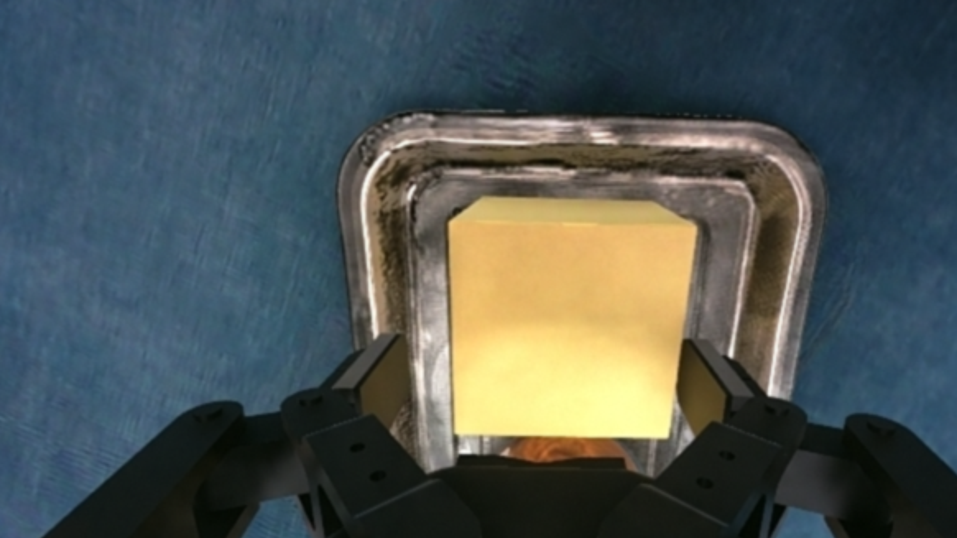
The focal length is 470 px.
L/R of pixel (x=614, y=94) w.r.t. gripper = right
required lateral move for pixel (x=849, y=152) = right
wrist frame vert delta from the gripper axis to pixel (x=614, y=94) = 3 inches up
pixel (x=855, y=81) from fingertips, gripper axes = 5 inches right, 4 inches up and 2 inches forward
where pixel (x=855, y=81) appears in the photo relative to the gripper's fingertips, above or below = above
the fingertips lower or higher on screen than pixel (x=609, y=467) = higher
